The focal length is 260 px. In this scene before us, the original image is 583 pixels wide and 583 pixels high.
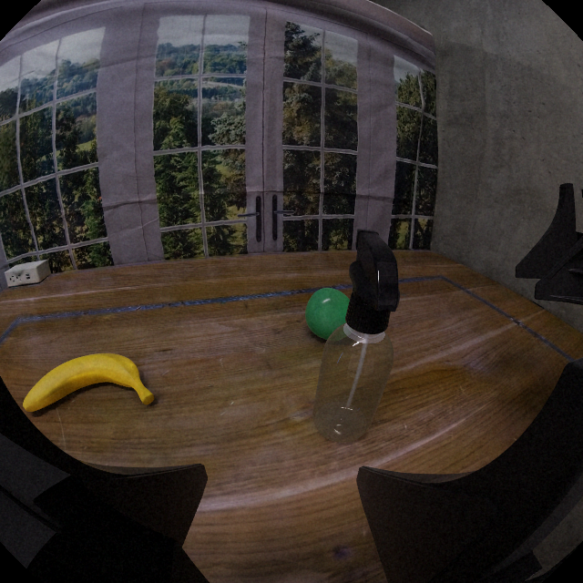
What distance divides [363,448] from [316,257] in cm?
57.4

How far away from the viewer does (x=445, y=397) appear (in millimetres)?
267

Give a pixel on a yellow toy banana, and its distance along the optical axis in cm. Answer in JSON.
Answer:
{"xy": [48, 385], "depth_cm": 19.4}

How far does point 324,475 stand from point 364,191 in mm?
768

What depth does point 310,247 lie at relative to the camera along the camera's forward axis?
78.7cm

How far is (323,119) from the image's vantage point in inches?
25.02

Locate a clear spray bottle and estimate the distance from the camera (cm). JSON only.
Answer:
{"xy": [359, 396], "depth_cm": 18.4}

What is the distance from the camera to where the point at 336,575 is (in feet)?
0.34

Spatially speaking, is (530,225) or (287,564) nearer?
(287,564)

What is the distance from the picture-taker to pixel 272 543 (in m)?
0.13

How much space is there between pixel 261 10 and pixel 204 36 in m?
0.18

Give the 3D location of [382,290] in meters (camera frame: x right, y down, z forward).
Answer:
(0.051, -0.001, 0.143)

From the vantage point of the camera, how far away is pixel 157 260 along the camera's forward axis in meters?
0.65

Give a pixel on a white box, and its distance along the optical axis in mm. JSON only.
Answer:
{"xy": [23, 271], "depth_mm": 449}

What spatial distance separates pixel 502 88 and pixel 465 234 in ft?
1.81

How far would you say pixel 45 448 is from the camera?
0.090 ft

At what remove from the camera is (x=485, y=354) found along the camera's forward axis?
1.114ft

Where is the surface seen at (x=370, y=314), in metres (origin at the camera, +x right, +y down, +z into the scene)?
(0.052, 0.015, 0.169)

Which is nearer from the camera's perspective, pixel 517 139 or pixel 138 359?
pixel 138 359

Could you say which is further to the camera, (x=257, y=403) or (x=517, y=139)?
(x=517, y=139)
